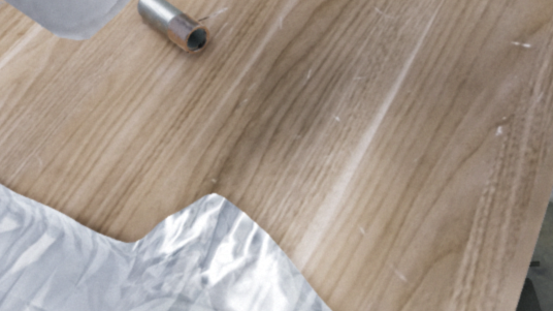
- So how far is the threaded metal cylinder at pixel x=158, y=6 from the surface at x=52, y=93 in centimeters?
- 10.0 centimeters
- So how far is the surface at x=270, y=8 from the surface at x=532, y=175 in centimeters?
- 23.7 centimeters
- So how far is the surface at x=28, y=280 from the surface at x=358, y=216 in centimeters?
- 19.5 centimeters
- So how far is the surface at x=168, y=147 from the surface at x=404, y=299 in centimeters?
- 18.3 centimeters
